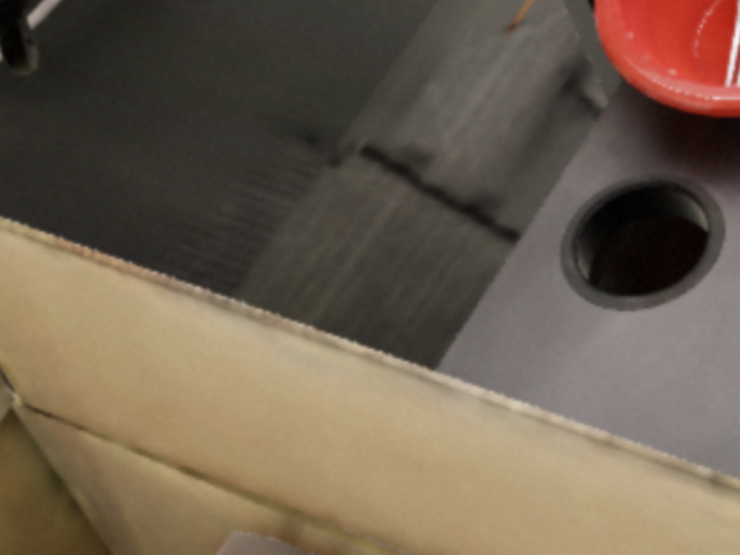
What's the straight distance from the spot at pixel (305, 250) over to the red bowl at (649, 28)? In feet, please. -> Roughly 3.4ft.
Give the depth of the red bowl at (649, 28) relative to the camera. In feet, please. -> About 5.2ft from the camera.
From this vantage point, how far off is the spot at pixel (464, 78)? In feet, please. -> Roughly 8.7ft.
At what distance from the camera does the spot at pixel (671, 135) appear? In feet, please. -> Estimated at 5.2ft.
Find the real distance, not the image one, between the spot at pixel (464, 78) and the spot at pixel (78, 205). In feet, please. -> Approximately 1.2ft.
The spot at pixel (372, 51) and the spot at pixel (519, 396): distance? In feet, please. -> That's roughly 4.0ft.
